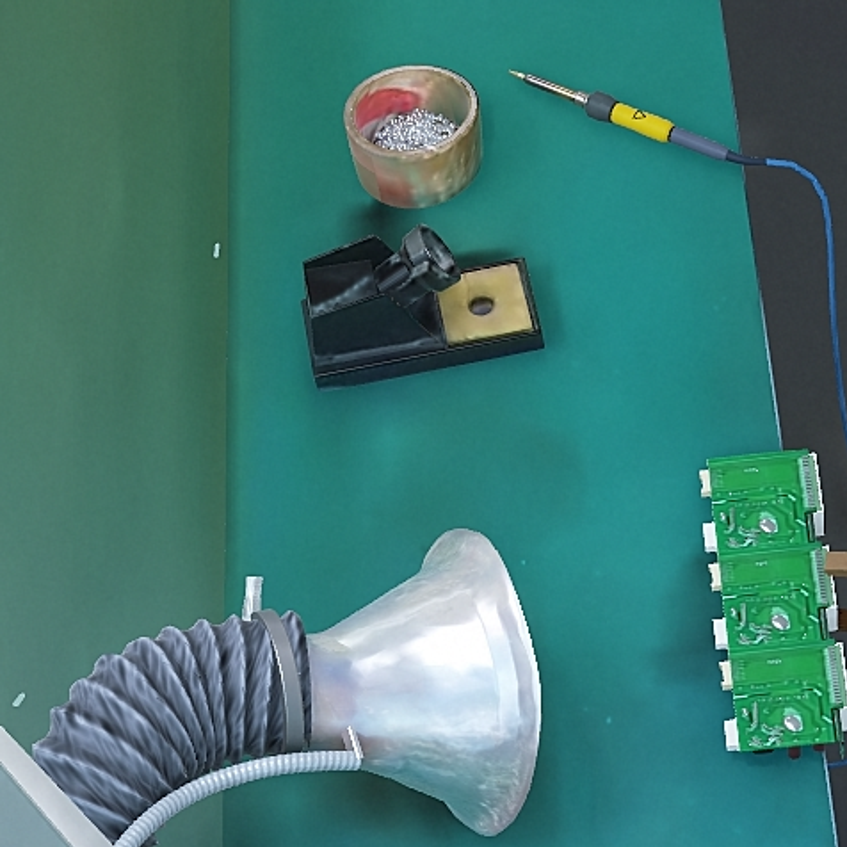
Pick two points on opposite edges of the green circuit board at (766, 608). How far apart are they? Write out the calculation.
True size: about 6.9 cm
Edges: (724, 613), (837, 601)
Apparent size = sqrt((837 - 724)^2 + (613 - 601)^2) = 114 px
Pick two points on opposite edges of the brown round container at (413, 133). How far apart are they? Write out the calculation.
True size: about 10.0 cm
Edges: (408, 65), (419, 207)
Apparent size = sqrt((419 - 408)^2 + (207 - 65)^2) = 142 px
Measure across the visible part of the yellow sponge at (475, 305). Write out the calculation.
True size: about 5.6 cm
Edges: (441, 313), (524, 296)
Apparent size = sqrt((524 - 441)^2 + (313 - 296)^2) = 85 px
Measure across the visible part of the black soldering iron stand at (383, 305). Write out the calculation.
True size: about 15.3 cm
Edges: (304, 321), (529, 277)
Apparent size = sqrt((529 - 304)^2 + (321 - 277)^2) = 229 px
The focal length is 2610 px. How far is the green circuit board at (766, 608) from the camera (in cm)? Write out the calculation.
Distance from the camera = focal length * true size / apparent size = 2610 * 6.9 / 114 = 158.0 cm
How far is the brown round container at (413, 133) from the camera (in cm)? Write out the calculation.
Distance from the camera = focal length * true size / apparent size = 2610 * 10.0 / 142 = 183.8 cm
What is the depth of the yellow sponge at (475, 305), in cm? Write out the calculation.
Distance from the camera = focal length * true size / apparent size = 2610 * 5.6 / 85 = 172.0 cm
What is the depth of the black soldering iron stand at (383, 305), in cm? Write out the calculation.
Distance from the camera = focal length * true size / apparent size = 2610 * 15.3 / 229 = 174.4 cm
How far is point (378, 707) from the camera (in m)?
1.417
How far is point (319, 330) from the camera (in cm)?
167.5
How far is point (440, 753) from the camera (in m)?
1.431
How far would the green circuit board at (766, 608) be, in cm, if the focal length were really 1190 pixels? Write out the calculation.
Distance from the camera = focal length * true size / apparent size = 1190 * 6.9 / 114 = 72.0 cm
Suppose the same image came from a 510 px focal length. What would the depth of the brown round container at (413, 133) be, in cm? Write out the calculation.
Distance from the camera = focal length * true size / apparent size = 510 * 10.0 / 142 = 35.9 cm
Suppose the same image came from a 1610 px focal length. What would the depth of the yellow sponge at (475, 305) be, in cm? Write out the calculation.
Distance from the camera = focal length * true size / apparent size = 1610 * 5.6 / 85 = 106.1 cm
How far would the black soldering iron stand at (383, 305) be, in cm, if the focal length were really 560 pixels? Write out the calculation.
Distance from the camera = focal length * true size / apparent size = 560 * 15.3 / 229 = 37.4 cm
